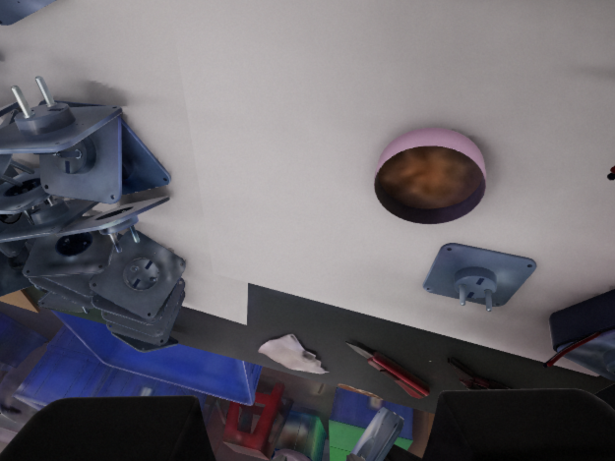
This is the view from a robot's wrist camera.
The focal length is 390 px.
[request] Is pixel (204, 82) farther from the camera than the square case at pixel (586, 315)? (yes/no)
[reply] no
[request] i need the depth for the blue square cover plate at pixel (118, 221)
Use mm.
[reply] It's about 263 mm away.
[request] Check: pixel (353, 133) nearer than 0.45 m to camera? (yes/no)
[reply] yes
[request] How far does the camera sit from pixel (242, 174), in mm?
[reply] Estimated at 273 mm.
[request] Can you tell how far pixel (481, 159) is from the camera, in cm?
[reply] 20.9 cm or so.
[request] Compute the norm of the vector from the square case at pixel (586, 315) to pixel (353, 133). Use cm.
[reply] It comes to 21.3 cm.
